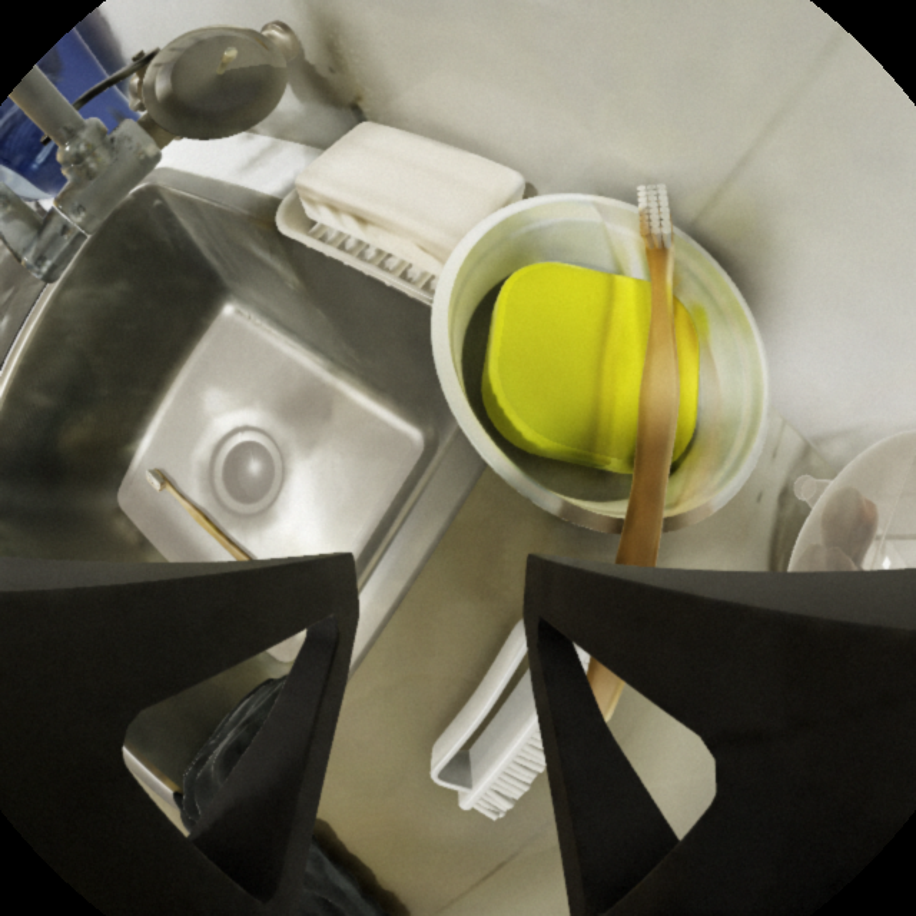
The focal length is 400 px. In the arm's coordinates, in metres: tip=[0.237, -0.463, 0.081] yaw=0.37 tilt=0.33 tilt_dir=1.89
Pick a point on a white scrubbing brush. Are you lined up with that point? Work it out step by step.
White scrubbing brush: pixel (507, 743)
Spot straight below the gripper: (445, 545)
Gap right in the image ≈ 0.023 m
Gap up in the image ≈ -0.078 m
Image right, in the arm's axes = (cos(yaw), sin(yaw)) = (cos(0.37), sin(0.37)) = (0.932, 0.362)
Image up, in the arm's axes = (-sin(yaw), cos(yaw)) = (-0.362, 0.932)
Move = gap right × image right + gap up × image up = 0.023 × (0.932, 0.362) + (-0.078) × (-0.362, 0.932) = (0.050, -0.064) m
Target = tip + move = (0.237, -0.463) + (0.050, -0.064) = (0.287, -0.527) m
Distance to move = √(0.050² + (-0.064)²) = 0.081 m
Lined up (within 0.02 m)? 0.081 ≥ 0.02, so no
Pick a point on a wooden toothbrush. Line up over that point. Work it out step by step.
Wooden toothbrush: pixel (660, 354)
Spot straight below the gripper: (445, 545)
Gap right in the image ≈ 0.068 m
Gap up in the image ≈ 0.062 m
Image right, in the arm's axes = (cos(yaw), sin(yaw)) = (cos(0.37), sin(0.37)) = (0.932, 0.362)
Image up, in the arm's axes = (-sin(yaw), cos(yaw)) = (-0.362, 0.932)
Move = gap right × image right + gap up × image up = 0.068 × (0.932, 0.362) + 0.062 × (-0.362, 0.932) = (0.041, 0.082) m
Target = tip + move = (0.237, -0.463) + (0.041, 0.082) = (0.278, -0.381) m
Distance to move = √(0.041² + 0.082²) = 0.092 m
Lined up already (within 0.02 m)? 0.092 ≥ 0.02, so no
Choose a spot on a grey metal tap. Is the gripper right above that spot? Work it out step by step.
Grey metal tap: pixel (216, 78)
Spot straight below the gripper: (445, 545)
Gap right in the image ≈ -0.103 m
Gap up in the image ≈ 0.194 m
Image right, in the arm's axes = (cos(yaw), sin(yaw)) = (cos(0.37), sin(0.37)) = (0.932, 0.362)
Image up, in the arm's axes = (-sin(yaw), cos(yaw)) = (-0.362, 0.932)
Move = gap right × image right + gap up × image up = -0.103 × (0.932, 0.362) + 0.194 × (-0.362, 0.932) = (-0.166, 0.144) m
Target = tip + move = (0.237, -0.463) + (-0.166, 0.144) = (0.071, -0.319) m
Distance to move = √((-0.166)² + 0.144²) = 0.220 m
Lined up (within 0.02 m)? 0.220 ≥ 0.02, so no
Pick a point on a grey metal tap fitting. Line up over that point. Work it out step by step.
Grey metal tap fitting: pixel (53, 259)
Spot straight below the gripper: (445, 545)
Gap right in the image ≈ -0.170 m
Gap up in the image ≈ 0.112 m
Image right, in the arm's axes = (cos(yaw), sin(yaw)) = (cos(0.37), sin(0.37)) = (0.932, 0.362)
Image up, in the arm's axes = (-sin(yaw), cos(yaw)) = (-0.362, 0.932)
Move = gap right × image right + gap up × image up = -0.170 × (0.932, 0.362) + 0.112 × (-0.362, 0.932) = (-0.199, 0.043) m
Target = tip + move = (0.237, -0.463) + (-0.199, 0.043) = (0.038, -0.420) m
Distance to move = √((-0.199)² + 0.043²) = 0.204 m
Lined up already (within 0.02 m)? 0.204 ≥ 0.02, so no
